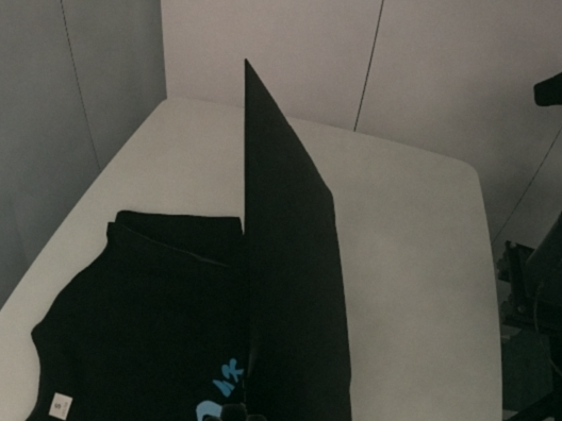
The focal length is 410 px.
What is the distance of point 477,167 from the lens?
780 millimetres

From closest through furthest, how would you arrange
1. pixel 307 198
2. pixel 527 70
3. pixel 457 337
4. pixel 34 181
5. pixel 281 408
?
pixel 281 408
pixel 307 198
pixel 457 337
pixel 34 181
pixel 527 70

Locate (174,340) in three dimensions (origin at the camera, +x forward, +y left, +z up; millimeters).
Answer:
(410, 112, -138)

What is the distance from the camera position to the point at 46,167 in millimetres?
547

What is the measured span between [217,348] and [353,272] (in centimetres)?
19.5

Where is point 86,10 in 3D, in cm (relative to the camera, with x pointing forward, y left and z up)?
(54.0, 29.5, 32.0)

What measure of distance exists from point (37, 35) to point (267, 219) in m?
0.48

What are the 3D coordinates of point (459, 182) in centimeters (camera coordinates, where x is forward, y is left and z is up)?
(66.0, -30.6, 5.0)

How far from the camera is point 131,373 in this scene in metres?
0.38

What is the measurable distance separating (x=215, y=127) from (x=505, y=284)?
2.932ft

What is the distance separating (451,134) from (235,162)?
425 millimetres

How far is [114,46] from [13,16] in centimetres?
26.0

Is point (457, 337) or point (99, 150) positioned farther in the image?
point (99, 150)

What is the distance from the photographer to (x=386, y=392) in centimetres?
39.5

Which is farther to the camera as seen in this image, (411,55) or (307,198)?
(411,55)

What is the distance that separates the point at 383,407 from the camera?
1.258 feet

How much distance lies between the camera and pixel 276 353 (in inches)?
6.20

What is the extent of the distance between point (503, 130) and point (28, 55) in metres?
0.81

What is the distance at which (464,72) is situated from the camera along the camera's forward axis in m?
0.66

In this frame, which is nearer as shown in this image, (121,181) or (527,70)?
(121,181)

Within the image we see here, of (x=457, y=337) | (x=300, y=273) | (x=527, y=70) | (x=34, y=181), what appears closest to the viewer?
(x=300, y=273)

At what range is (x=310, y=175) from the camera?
302 mm

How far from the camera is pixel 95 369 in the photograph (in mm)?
372
